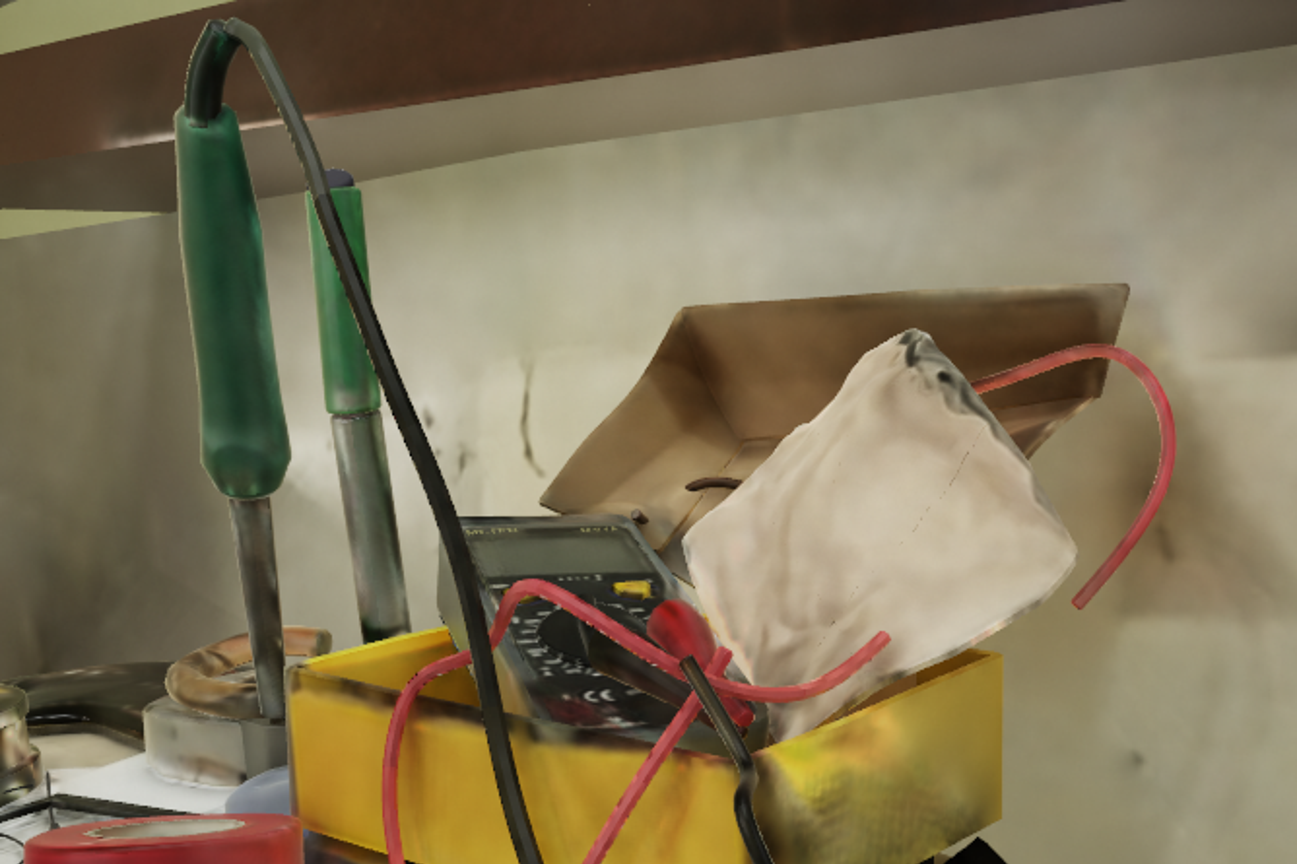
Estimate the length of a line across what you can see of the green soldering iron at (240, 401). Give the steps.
True span ≈ 23.4 cm
Edge pixels: (205, 27), (271, 723)
Apparent span = √((271 − 205)² + (723 − 27)²) = 699 px
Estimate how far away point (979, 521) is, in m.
0.42
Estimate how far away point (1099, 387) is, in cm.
48.2
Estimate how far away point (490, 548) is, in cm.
50.3
